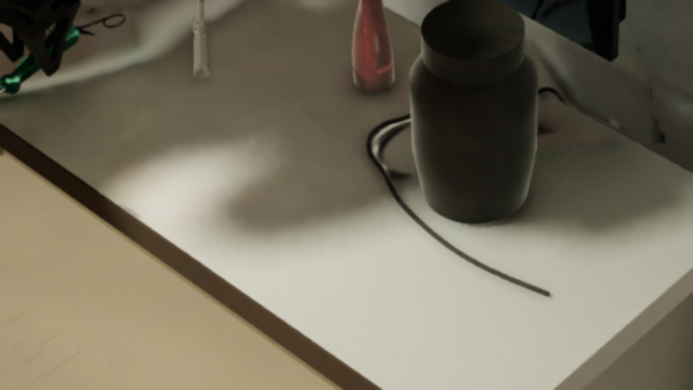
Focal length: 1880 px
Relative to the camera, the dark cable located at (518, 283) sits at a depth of 1.52 m.
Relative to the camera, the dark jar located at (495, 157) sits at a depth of 1.51 m.
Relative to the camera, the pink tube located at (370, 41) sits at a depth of 1.66 m.
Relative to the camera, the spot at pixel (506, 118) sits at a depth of 1.49 m.
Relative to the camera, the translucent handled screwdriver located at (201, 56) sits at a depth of 1.74 m.
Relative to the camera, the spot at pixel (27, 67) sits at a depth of 1.74 m.
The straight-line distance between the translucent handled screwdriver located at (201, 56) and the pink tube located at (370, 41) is 0.17 m.
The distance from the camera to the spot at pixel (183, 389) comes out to 2.44 m.
